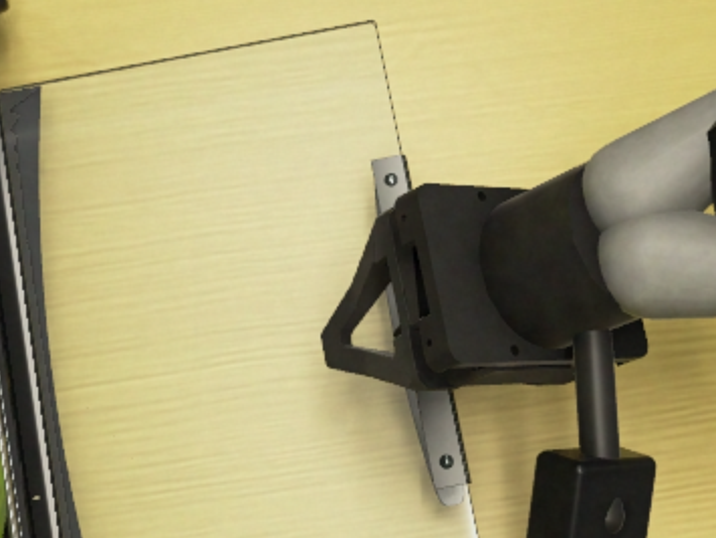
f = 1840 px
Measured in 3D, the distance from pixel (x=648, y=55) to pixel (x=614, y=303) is 24.1 centimetres.
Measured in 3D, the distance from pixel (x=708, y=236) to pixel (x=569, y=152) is 21.8 centimetres.
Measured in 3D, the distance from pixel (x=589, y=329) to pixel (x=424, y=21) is 23.8 centimetres.
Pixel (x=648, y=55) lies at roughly 82.3 centimetres from the camera.
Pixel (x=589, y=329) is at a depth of 63.2 centimetres.
